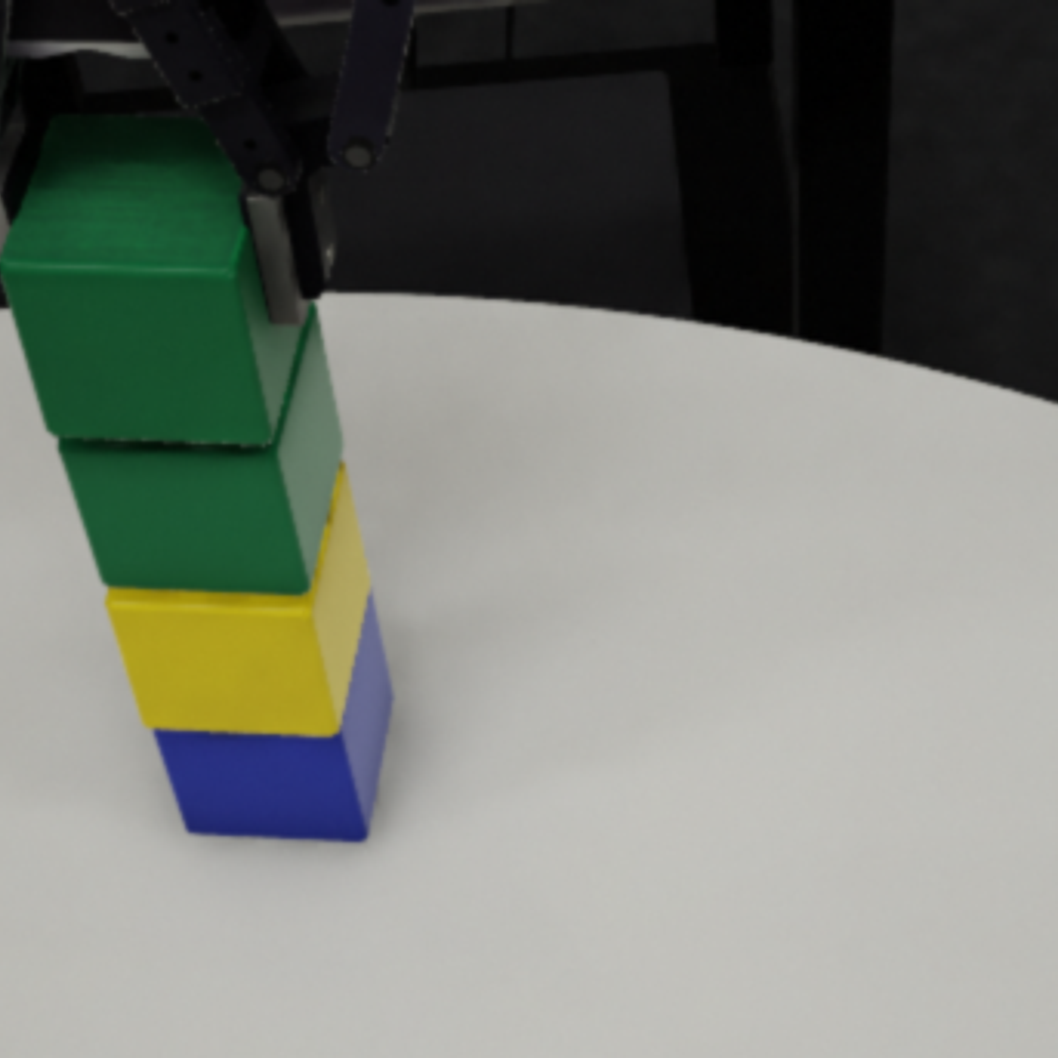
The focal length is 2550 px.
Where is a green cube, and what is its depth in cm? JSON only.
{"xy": [137, 239], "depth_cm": 51.2}
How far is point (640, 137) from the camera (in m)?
1.651
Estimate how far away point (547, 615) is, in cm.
71.1
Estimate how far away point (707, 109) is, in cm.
180.3
